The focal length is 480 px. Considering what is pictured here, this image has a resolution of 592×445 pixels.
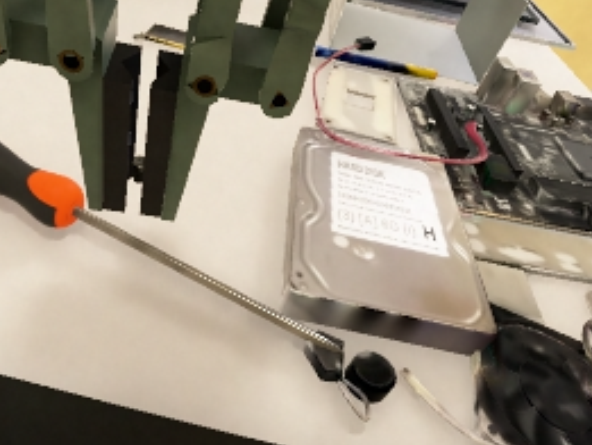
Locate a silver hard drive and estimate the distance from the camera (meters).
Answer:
(413, 278), 0.253 meters

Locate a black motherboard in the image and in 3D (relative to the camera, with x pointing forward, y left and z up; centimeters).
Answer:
(584, 180), at (40.7, -21.7, 3.1)

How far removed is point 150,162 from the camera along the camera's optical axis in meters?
0.143

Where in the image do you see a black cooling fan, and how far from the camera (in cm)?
(579, 439), 23.1 cm

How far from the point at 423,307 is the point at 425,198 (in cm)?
8.8

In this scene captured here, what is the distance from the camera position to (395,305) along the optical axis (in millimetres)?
236

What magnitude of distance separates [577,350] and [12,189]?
0.988 feet

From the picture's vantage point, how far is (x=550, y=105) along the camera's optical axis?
0.491 metres

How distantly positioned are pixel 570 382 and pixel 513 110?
0.283 metres

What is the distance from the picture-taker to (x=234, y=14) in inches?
4.29

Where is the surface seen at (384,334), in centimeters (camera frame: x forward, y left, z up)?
(24.3, -4.1, -5.6)

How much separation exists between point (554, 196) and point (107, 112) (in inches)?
12.97

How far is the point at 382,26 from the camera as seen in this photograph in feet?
1.834

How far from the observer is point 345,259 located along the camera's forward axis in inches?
9.80

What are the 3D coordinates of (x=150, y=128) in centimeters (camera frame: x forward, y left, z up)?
(13.4, 4.3, 2.7)

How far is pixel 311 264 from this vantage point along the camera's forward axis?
24.0 cm

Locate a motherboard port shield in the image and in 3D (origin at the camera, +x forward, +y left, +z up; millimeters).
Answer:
[495, 246], at (321, -121, -16)

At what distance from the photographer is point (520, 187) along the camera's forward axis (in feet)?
1.236
